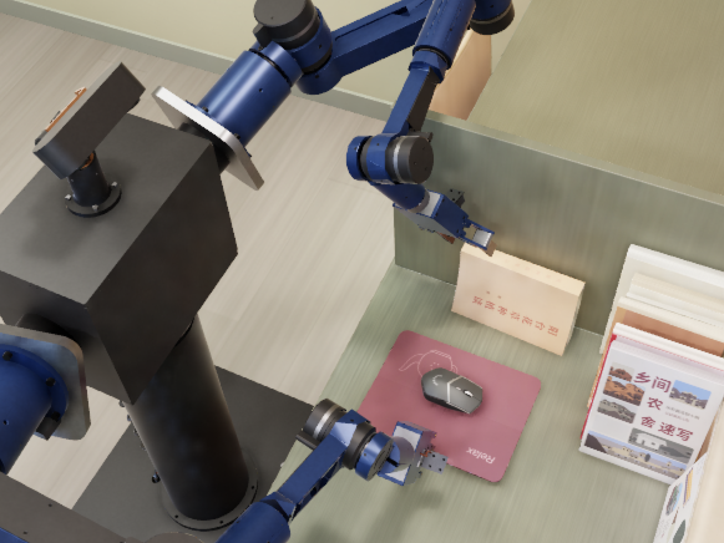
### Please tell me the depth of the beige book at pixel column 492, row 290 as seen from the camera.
1.66 meters.

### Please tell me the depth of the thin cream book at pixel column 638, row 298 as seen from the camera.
1.46 meters.

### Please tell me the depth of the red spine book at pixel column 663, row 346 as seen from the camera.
1.38 meters.

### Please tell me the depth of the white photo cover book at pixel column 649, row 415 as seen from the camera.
1.44 meters.

